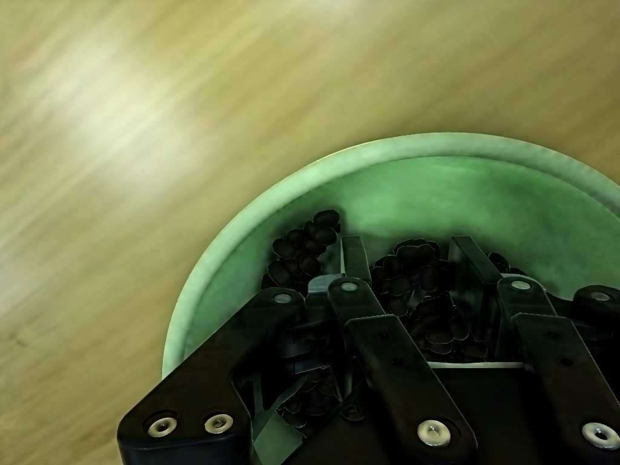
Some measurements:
Find the distance between pixel <283, 112> and pixel <192, 355>. Use millimeters. Just the number.

94

Estimate the camera's range to pixel <355, 295>. Use millimeters. Just the number.

121

Tell me the distance from the camera to pixel <243, 267>. Use millimeters. Just the number.

163

how far away is pixel <192, 355> from the camera in this shot
Use millimeters. Just the number.

98

How far does pixel <355, 295> sit from pixel <434, 365> in millimeters? Just the number.

29

